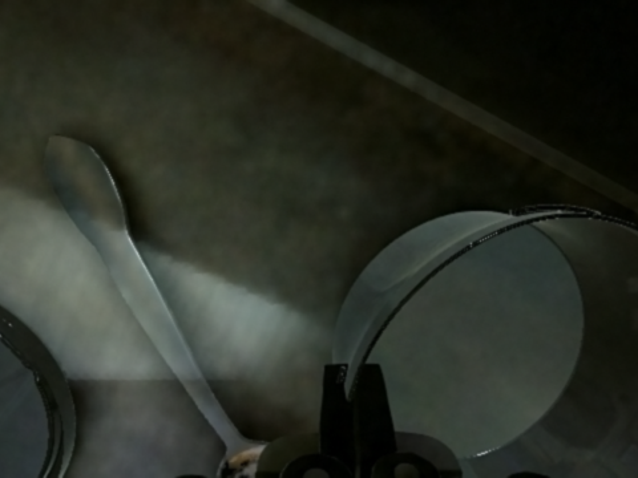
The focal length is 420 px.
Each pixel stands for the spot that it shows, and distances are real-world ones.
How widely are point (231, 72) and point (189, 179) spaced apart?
3.6cm

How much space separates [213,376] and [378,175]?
92mm

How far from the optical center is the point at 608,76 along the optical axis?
0.077m

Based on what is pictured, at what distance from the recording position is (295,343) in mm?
151

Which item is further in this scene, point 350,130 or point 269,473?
point 350,130

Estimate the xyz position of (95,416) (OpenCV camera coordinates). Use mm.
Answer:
(-80, 64, 155)

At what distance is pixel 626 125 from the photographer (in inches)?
3.64

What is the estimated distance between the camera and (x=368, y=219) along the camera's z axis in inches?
5.56

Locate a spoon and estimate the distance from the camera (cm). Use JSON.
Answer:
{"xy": [91, 175], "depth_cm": 13.0}

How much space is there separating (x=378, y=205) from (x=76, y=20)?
10.6 cm

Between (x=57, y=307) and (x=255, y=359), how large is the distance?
6.9 cm

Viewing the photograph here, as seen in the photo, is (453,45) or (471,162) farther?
(471,162)

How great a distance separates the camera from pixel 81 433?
15.6cm

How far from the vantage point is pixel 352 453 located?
0.257 feet

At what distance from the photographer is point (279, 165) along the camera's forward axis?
137mm

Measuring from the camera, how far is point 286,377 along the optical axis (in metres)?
0.154

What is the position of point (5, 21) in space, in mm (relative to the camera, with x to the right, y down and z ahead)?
(-90, -63, 126)
